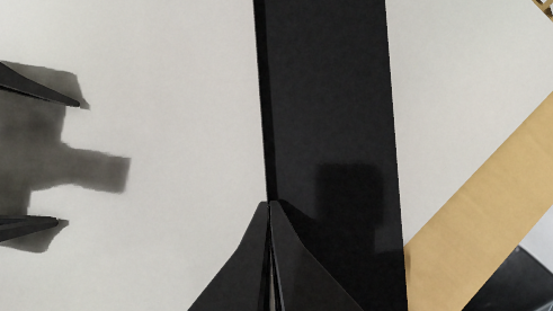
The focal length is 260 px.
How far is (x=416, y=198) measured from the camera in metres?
0.198

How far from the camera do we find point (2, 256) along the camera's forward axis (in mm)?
180

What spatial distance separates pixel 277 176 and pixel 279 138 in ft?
0.056

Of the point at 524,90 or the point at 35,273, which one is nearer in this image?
the point at 35,273

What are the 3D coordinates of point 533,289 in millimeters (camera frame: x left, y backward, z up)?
(-319, -333, -167)

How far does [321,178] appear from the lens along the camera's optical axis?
121 mm

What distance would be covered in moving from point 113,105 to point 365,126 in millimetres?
172

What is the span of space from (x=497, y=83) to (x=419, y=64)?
61 millimetres

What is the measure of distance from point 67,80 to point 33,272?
5.44 inches

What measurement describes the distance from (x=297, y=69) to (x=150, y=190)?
0.447 feet

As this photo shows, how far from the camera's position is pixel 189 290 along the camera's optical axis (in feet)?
0.608

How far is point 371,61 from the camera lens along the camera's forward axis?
130 millimetres

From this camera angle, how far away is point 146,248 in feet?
0.607

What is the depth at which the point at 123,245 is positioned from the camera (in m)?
0.184

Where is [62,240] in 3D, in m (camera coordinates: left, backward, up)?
(0.152, -0.182, -0.061)

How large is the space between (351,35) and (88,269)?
0.226m

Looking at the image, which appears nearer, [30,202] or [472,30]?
[30,202]

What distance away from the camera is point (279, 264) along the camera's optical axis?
64 mm

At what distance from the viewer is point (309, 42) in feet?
0.403

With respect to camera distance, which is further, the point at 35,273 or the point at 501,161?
the point at 501,161

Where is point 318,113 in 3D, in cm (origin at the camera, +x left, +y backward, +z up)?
(-1.9, -12.2, 1.9)
